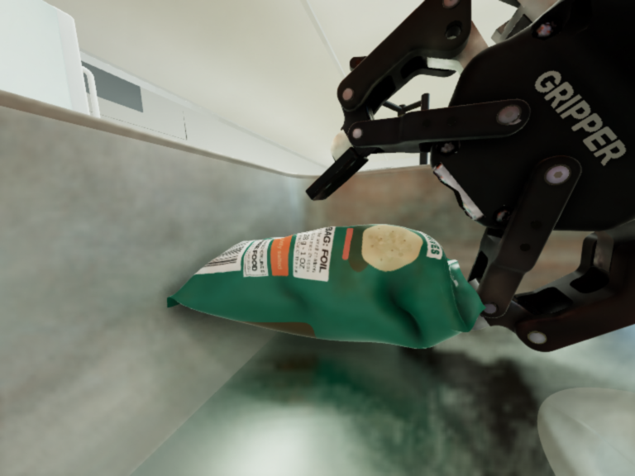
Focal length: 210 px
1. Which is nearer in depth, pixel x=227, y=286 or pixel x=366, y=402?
Pixel x=366, y=402.
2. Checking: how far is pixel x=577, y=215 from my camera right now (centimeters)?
7.8 centimetres.
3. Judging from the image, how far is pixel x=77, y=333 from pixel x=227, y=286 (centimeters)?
5.5 centimetres.
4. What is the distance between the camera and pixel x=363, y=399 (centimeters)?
8.2 centimetres.
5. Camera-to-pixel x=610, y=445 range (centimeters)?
6.8 centimetres.
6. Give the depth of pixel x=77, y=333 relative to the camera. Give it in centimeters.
8.1 centimetres.
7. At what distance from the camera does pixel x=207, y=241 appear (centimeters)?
13.6 centimetres.
